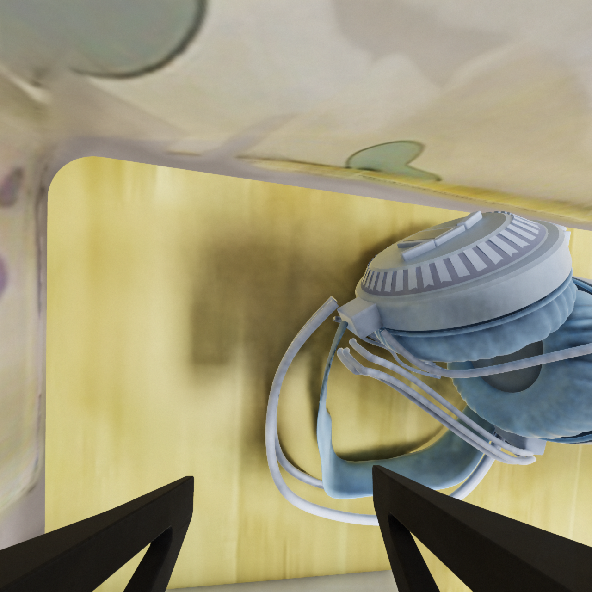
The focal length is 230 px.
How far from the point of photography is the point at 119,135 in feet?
0.505

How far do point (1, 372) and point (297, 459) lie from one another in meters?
0.212

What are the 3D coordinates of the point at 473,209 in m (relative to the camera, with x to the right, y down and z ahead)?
(0.213, -0.104, 0.276)

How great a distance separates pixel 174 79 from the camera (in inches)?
3.73

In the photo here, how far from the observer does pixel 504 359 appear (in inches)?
5.72

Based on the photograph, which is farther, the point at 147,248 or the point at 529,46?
the point at 147,248

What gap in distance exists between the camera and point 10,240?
15.0 cm

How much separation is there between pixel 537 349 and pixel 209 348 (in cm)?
20.5

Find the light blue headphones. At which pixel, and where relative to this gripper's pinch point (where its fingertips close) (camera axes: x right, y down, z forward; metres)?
[540,353], offset (0.137, -0.041, 0.039)

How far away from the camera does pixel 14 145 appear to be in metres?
0.140

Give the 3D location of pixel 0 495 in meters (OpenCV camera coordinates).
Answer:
(-0.203, 0.137, 0.157)

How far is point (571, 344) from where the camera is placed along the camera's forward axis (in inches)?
4.14

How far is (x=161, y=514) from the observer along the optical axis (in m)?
0.065

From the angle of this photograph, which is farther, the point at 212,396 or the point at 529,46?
the point at 212,396

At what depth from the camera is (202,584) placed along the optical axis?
0.595ft

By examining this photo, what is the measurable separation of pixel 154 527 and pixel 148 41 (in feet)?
0.482

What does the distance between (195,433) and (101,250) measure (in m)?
0.151

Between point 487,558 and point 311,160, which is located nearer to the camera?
point 487,558
